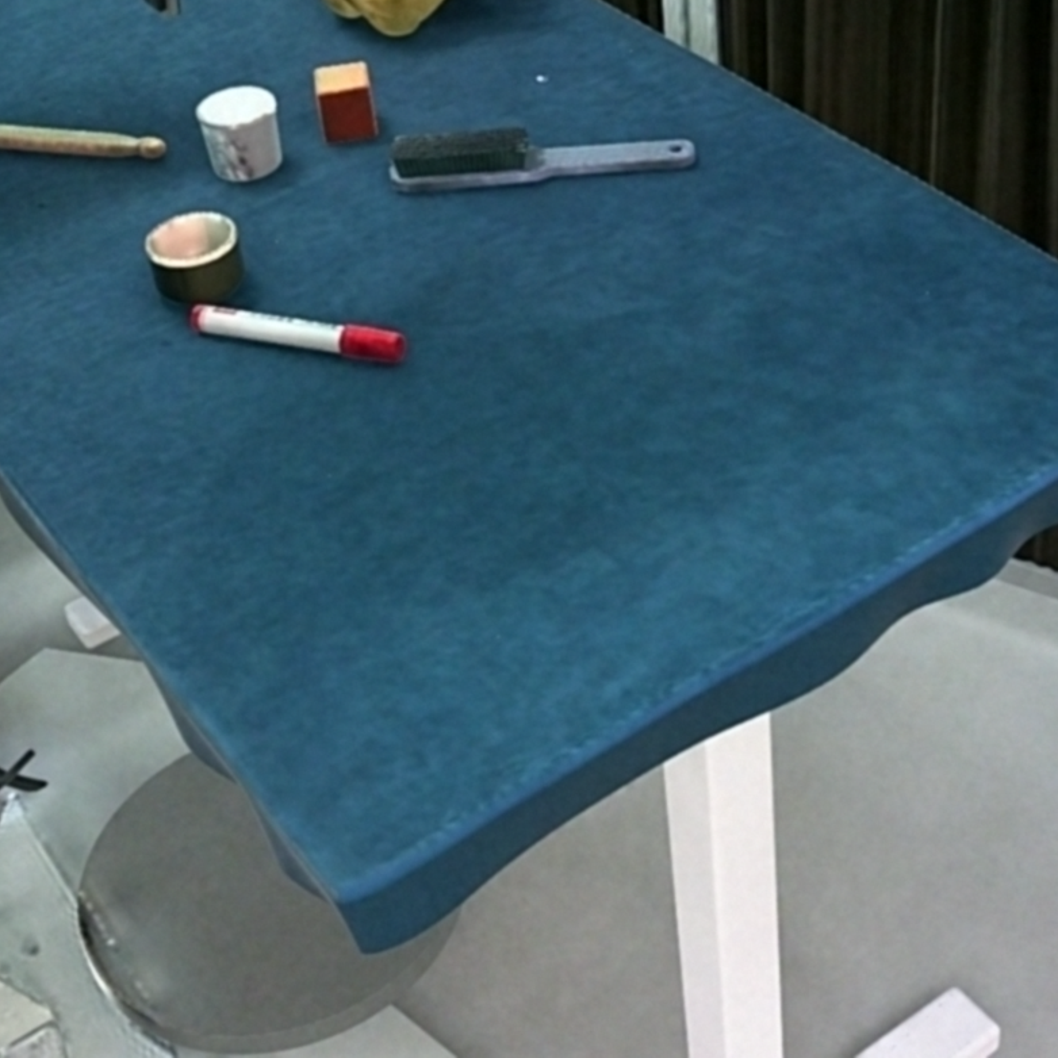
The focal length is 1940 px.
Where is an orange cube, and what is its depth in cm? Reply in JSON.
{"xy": [338, 83], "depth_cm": 138.0}
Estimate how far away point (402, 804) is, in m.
0.90
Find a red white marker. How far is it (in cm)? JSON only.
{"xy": [207, 319], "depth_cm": 120.9}
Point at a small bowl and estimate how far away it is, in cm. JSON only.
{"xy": [206, 269], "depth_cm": 122.4}
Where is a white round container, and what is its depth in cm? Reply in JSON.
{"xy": [230, 163], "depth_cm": 135.5}
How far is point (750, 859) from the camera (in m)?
1.24
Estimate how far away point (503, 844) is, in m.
0.92
